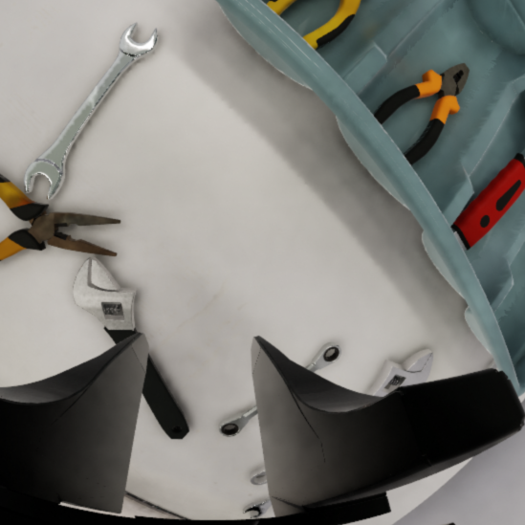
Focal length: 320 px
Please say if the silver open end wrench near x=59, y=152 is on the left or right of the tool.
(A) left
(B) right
A
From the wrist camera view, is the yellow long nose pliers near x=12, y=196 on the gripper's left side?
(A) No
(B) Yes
B
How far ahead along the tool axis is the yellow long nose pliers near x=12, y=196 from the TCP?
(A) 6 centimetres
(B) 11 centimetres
B
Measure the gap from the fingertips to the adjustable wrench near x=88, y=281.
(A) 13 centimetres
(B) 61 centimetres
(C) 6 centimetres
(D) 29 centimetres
A
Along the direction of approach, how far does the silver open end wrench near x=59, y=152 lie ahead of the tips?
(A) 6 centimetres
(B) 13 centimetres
B
